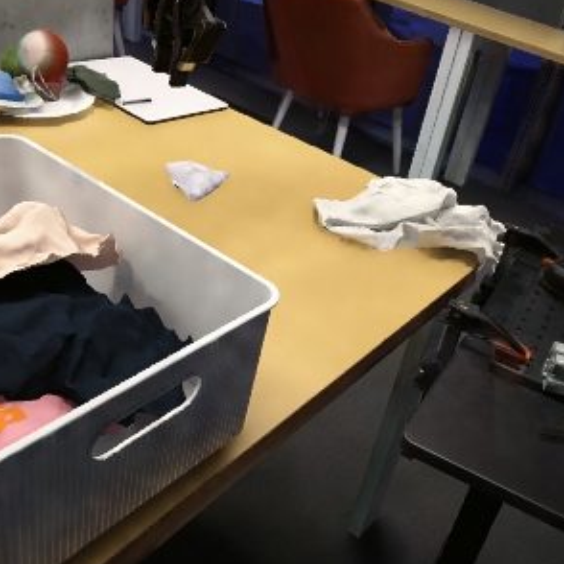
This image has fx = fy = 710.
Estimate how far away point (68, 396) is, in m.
0.563
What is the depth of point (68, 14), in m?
1.342
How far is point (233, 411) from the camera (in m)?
0.629
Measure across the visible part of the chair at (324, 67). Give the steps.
Real size ≈ 63.3 cm
Endpoints: (268, 51), (418, 94)
Apparent size = sqrt((418 - 268)^2 + (94 - 51)^2) = 156 px
